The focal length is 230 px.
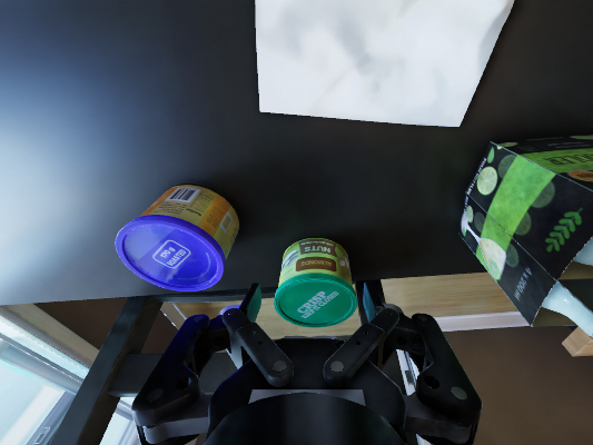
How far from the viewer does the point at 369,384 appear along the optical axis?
0.322ft

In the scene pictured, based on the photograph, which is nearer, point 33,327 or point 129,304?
point 129,304

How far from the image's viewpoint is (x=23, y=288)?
0.36 metres

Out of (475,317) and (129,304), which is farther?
(475,317)

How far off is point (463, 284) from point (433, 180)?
155.1cm

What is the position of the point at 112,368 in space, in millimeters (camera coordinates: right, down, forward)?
(-237, 192, 329)

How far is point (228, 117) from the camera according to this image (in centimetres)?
19.8

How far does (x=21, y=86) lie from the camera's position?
0.654ft

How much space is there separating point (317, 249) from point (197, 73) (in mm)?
185

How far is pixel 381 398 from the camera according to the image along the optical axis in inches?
3.62

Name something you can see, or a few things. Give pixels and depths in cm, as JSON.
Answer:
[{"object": "green can", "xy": [334, 258], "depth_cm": 24.3}]

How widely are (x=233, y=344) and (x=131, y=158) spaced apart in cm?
19.5

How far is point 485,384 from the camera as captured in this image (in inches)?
49.23

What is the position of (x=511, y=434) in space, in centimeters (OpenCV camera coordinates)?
(111.4, 108.8, 107.4)

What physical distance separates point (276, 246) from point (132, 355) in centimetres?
26.4

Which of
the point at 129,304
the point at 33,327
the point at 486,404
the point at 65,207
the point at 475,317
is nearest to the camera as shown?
the point at 65,207

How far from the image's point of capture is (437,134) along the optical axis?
7.40 inches

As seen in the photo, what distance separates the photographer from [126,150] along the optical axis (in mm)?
224
